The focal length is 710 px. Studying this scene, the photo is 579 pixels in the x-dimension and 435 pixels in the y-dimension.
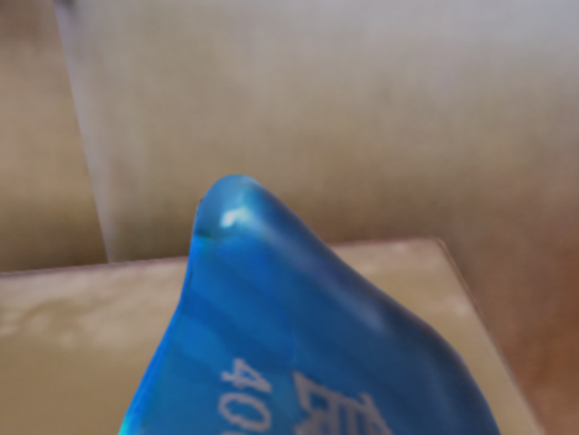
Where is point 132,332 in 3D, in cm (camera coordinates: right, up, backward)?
(-5.1, -3.8, -23.6)

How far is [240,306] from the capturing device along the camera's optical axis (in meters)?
0.164

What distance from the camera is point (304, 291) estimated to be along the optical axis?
174 mm

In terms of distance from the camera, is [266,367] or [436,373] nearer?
[266,367]

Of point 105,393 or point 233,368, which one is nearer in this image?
point 233,368

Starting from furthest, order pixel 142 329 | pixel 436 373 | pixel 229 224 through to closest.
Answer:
pixel 142 329, pixel 229 224, pixel 436 373

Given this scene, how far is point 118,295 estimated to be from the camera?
0.254 m

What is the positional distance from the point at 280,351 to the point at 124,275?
0.125m

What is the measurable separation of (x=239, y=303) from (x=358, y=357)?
0.099ft

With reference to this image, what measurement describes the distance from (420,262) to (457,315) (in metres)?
0.034

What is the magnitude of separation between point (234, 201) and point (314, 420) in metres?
0.077

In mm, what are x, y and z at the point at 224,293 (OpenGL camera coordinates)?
(-15, -18, -167)

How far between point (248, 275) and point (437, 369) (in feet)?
0.170

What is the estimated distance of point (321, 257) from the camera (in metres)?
0.187

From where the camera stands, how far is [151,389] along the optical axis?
0.138 meters

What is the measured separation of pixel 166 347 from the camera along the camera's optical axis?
5.90 inches

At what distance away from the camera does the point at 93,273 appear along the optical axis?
267 mm

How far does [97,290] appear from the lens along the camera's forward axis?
0.258 meters

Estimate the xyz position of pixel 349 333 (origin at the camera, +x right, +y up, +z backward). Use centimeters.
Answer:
(1.4, -2.8, -16.8)

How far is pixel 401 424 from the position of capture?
150 millimetres

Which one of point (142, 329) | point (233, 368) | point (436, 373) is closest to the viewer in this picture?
point (233, 368)

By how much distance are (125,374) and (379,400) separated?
96 millimetres
